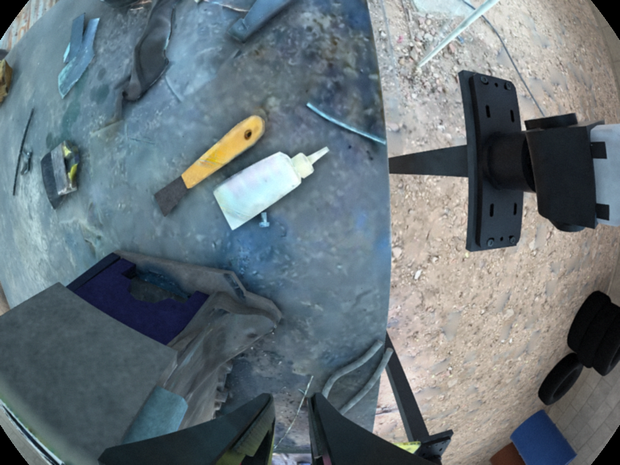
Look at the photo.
(1) Tell me the distance from the viewpoint to the white squeeze bottle located at [273, 183].
Solution: ~22.4 centimeters
(2) Seen from the camera, which is farther off, the dark rag or the wide paint brush located at [59, 186]?
Solution: the wide paint brush
(3) whats closer to the camera the blue-grey tapered bar or the slip joint pliers located at [325, 392]
Solution: the blue-grey tapered bar
(4) What's the range from the camera to the jagged blue-grey scrap?
Solution: ~20.5 centimeters
(5) How wide do my fingers need to spread to hold the white squeeze bottle located at [273, 183]?
Solution: ~4.4 centimeters
